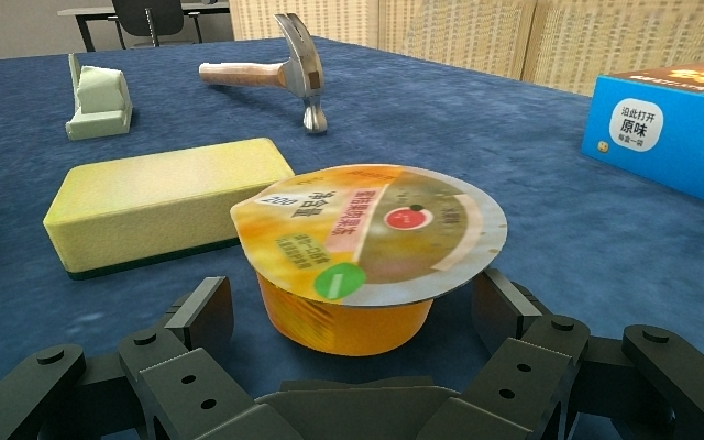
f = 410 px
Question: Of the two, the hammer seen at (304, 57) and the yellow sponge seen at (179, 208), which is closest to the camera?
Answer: yellow sponge

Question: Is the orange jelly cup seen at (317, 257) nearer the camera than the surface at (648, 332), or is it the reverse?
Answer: surface at (648, 332)

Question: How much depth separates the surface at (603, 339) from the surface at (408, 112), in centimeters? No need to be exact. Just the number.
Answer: 31

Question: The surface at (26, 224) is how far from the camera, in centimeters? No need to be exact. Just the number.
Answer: 23

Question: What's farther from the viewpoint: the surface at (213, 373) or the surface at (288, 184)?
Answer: surface at (288, 184)

